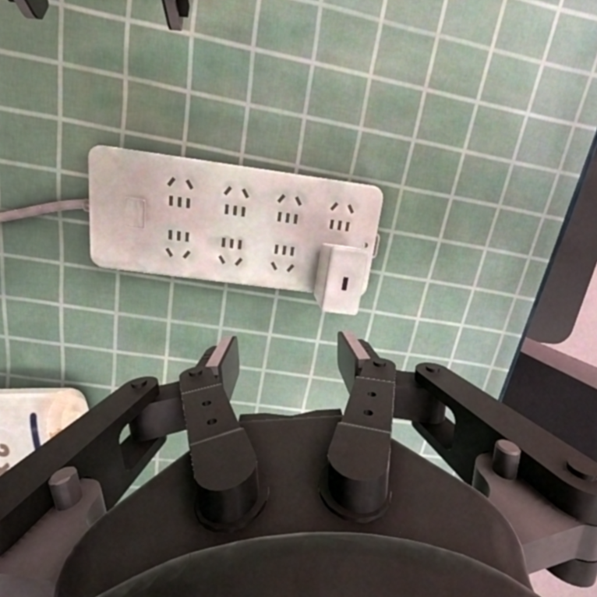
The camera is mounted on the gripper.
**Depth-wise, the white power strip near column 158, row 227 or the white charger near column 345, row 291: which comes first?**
The white charger

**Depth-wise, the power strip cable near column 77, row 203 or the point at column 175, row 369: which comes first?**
The power strip cable near column 77, row 203

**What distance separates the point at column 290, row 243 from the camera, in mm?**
230 millimeters

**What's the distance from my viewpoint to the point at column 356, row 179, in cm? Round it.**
25 centimeters

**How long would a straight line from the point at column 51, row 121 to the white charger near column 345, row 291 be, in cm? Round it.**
27 centimeters

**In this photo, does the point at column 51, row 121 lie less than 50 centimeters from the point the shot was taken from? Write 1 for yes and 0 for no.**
1

